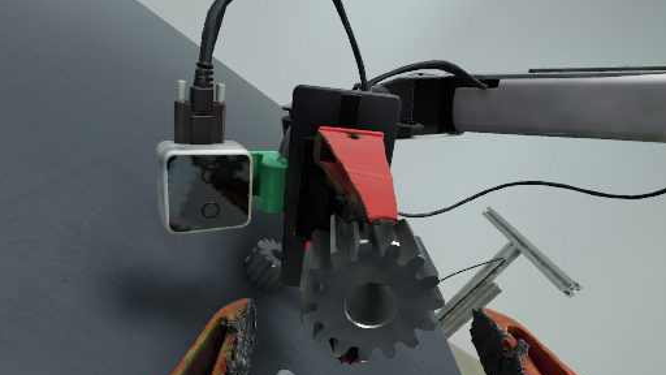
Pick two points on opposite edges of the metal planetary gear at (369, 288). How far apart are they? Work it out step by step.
Real size: about 4.1 cm
Opposite edges: (300, 284), (442, 294)
Apparent size = sqrt((442 - 300)^2 + (294 - 284)^2) = 142 px
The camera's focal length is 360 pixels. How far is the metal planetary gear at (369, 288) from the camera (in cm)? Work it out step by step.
Depth = focal length * real size / apparent size = 360 * 4.1 / 142 = 10.4 cm
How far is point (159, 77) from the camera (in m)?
0.582
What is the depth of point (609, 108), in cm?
41.3
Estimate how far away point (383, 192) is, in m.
0.108
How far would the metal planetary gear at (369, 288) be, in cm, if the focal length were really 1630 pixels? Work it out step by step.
Depth = focal length * real size / apparent size = 1630 * 4.1 / 142 = 47.1 cm
